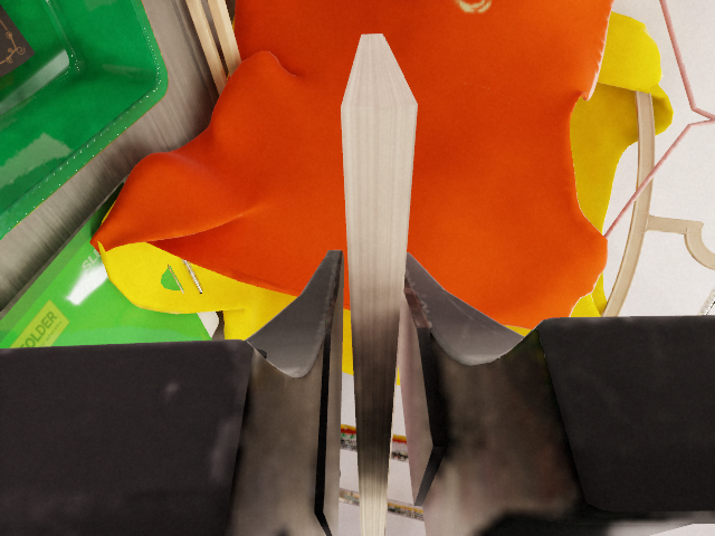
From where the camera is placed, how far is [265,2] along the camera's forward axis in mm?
514

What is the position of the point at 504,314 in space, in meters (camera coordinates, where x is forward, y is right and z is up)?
(0.447, 0.130, -0.041)

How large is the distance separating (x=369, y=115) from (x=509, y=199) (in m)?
0.365

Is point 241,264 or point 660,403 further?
point 241,264

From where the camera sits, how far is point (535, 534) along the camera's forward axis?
0.057 meters

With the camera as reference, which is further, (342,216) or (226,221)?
(342,216)

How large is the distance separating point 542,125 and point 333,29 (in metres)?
0.218

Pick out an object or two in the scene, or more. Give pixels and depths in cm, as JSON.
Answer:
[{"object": "wooden clothes rack", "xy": [216, 72], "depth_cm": 53.2}, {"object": "beige clothes hanger", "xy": [646, 222], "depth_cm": 53.8}, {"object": "pink hanger", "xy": [693, 107], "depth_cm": 42.3}]

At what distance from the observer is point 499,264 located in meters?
0.446

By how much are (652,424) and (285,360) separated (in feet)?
0.162

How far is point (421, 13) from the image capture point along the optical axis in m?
0.435

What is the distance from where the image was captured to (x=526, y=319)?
1.475ft

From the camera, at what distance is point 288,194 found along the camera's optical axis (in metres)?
0.476

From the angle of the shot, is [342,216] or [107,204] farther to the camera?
[342,216]

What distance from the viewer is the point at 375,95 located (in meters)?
0.089

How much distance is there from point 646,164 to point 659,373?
23.36 inches

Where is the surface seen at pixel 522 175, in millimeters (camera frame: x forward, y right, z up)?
(412, 134, 75)

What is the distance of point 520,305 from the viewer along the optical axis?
446 millimetres
